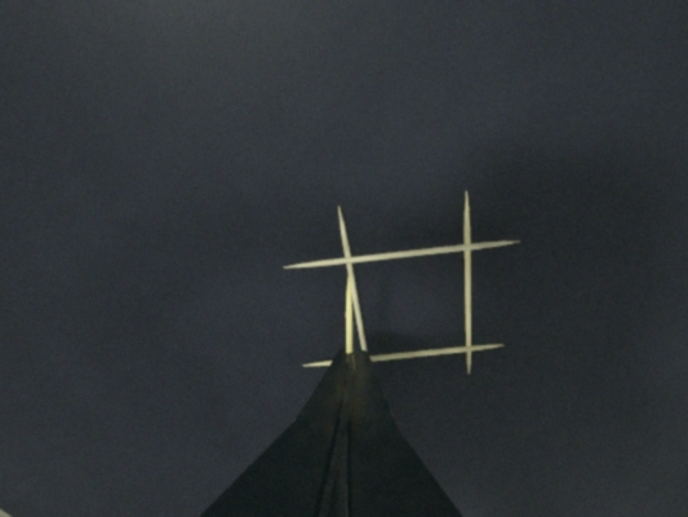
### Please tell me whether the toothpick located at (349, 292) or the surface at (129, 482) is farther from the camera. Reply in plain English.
That would be the surface at (129, 482).

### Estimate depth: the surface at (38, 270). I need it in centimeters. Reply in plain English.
Somewhere near 11.4 cm.

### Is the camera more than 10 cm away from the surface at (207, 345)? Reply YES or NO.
YES

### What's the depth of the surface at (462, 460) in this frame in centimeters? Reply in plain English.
14.6 cm.

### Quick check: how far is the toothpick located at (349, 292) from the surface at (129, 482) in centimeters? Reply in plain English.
The distance is about 14.8 cm.

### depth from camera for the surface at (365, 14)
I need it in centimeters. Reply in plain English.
I'd estimate 7.7 cm.

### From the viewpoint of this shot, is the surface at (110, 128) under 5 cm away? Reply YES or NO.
NO

